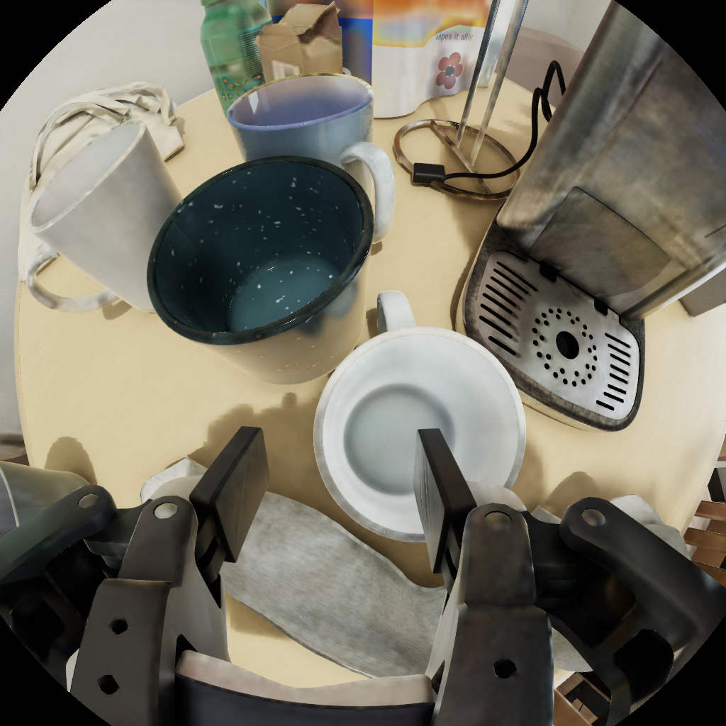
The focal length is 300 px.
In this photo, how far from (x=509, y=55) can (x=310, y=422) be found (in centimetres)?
30.5

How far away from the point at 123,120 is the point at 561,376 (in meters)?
0.531

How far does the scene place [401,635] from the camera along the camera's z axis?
0.121m

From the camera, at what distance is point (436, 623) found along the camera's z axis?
0.397 ft

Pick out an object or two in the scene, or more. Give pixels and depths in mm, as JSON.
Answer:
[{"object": "drip tray", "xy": [549, 297], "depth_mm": 186}, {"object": "tall light gray mug", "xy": [111, 238], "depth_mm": 115}, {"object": "metal paper towel holder", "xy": [461, 126], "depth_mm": 222}, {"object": "dark green mug", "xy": [245, 267], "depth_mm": 192}]

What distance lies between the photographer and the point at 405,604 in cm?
12.9

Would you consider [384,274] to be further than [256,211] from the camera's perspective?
Yes

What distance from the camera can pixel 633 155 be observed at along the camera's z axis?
0.082 meters

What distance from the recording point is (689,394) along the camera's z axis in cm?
18.5

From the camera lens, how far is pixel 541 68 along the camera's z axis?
394 millimetres

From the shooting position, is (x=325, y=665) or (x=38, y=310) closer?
(x=325, y=665)

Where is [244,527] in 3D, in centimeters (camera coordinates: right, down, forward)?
(-3.1, 4.3, 6.8)

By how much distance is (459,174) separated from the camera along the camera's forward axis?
0.224m

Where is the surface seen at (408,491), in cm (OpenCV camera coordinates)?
(2.6, 7.5, 16.5)

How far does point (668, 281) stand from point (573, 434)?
0.131m

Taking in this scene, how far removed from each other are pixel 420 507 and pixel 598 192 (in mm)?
183

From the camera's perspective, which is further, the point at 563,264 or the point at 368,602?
the point at 563,264

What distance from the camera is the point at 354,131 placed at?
12.8 cm
